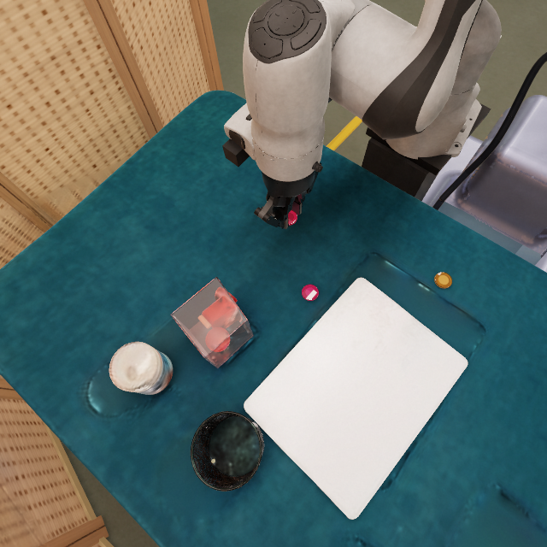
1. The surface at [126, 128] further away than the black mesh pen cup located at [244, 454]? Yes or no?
yes
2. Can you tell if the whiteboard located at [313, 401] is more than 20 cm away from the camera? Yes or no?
yes
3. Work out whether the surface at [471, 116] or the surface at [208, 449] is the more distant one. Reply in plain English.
Looking at the surface at [471, 116] and the surface at [208, 449], the one further back is the surface at [471, 116].
